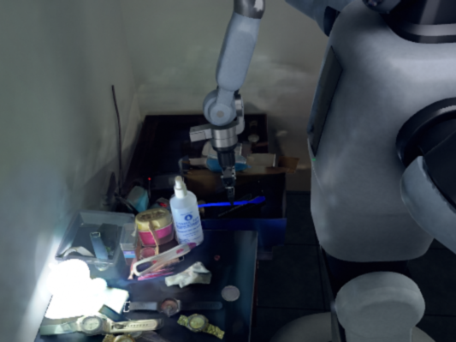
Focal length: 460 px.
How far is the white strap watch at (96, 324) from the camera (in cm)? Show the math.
True size ≈ 23.8 cm
Edge pixels: (60, 324), (163, 324)
Apparent size = 163 − 60 = 103 px
Depth = focal length × true size ÷ apparent size = 460 × 23.8 ÷ 103 = 106.3 cm
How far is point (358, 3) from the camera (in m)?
0.642
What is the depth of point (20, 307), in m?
1.013
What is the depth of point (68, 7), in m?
1.258
